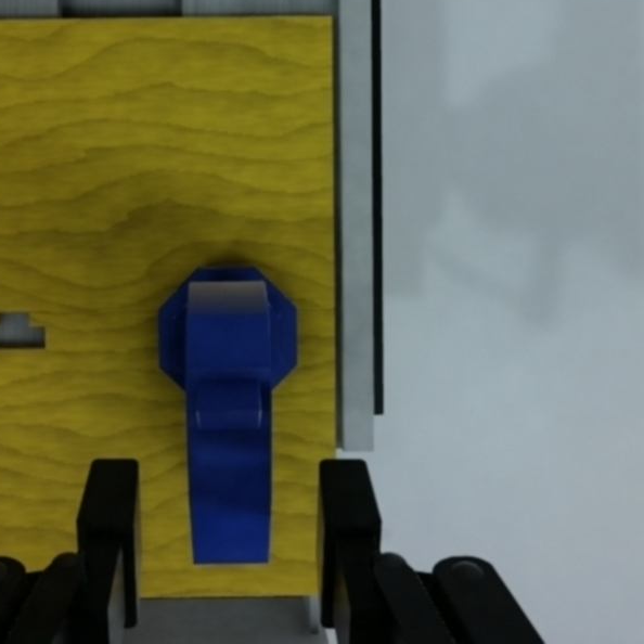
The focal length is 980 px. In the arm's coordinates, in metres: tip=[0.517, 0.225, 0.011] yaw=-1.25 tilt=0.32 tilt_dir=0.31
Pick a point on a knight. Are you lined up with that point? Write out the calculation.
Knight: at (234, 314)
Going straight down, the gripper lands at: (229, 500)
Offset right in the picture ~ 0.001 m
Offset up in the picture ~ 0.031 m
Picture right, in the arm's axes = (cos(yaw), sin(yaw)) = (cos(-1.25), sin(-1.25)) = (0.315, -0.949)
Picture up, in the arm's axes = (-sin(yaw), cos(yaw)) = (0.949, 0.315)
Move = offset right * picture right + offset up * picture up = 0.001 * (0.315, -0.949) + 0.031 * (0.949, 0.315) = (0.030, 0.009) m
Target = tip + move = (0.517, 0.225) + (0.030, 0.009) = (0.547, 0.234) m
Length of the move = sqrt(0.030**2 + 0.009**2) = 0.031 m
Lined up (within 0.02 m)? 0.031 >= 0.02, so no
